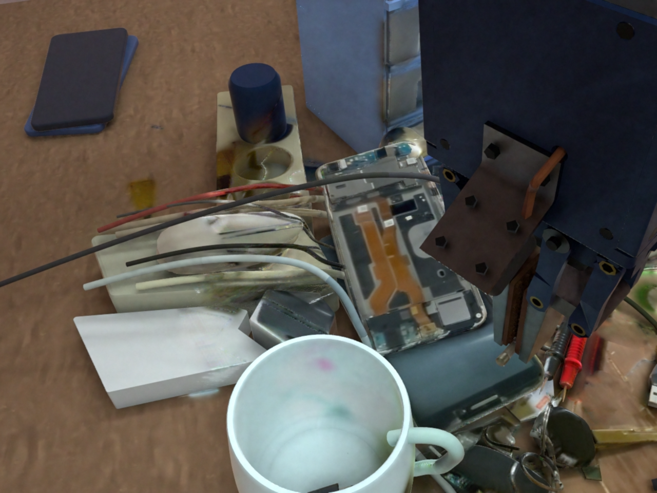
Prompt: what is distance of the mug at column 337, row 431 to the camera
Round it. Reply in plain English.
Response: That's 39 cm.

Prompt: what is distance of the white box at column 200, row 360 to the camera
Round it. Reply in plain English.
Response: That's 41 cm.

Prompt: what is distance of the point at column 296, row 401 to the camera
Round it. Reply in plain English.
Response: That's 38 cm.

Prompt: what is distance of the point at column 345, row 162 to the camera
Round it. Reply in plain English.
Response: That's 48 cm.

Prompt: what is distance of the point at column 441, row 418 to the camera
Round it. Reply in plain English.
Response: That's 37 cm.

